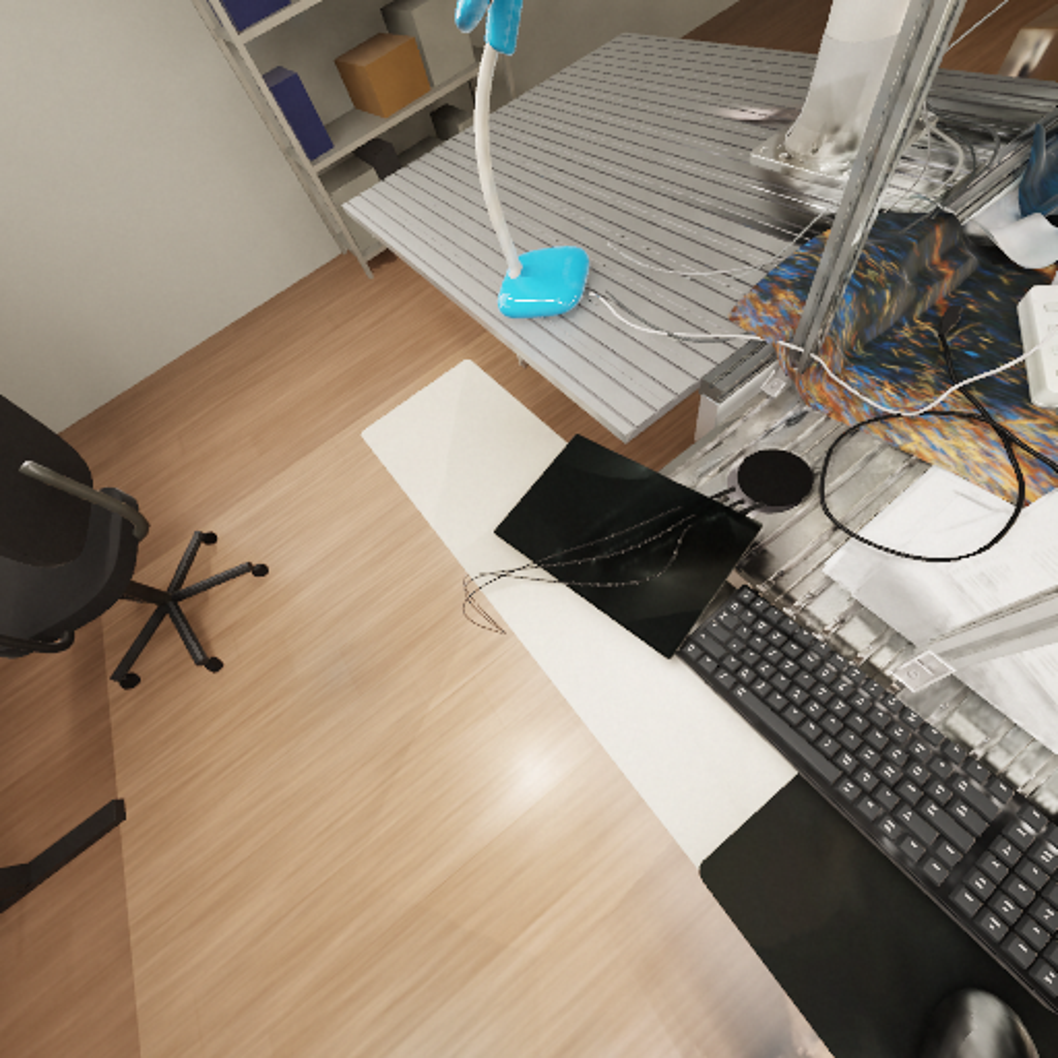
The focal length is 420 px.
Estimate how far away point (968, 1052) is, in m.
0.329
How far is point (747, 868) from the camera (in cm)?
42.9
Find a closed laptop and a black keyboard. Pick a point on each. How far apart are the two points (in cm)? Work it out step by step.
Closed laptop: pixel (558, 503), depth ≈ 65.5 cm
Black keyboard: pixel (759, 647), depth ≈ 50.1 cm
Gap in the image plane ≈ 28.9 cm
Depth gap = 65.5 - 50.1 = 15.4 cm
Distance = sqrt(gap in the image plane^2 + depth gap^2) = sqrt(28.9^2 + 15.4^2) = 32.7 cm
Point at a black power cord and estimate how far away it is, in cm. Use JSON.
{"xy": [1013, 461], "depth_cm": 53.3}
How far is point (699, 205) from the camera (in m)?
0.813
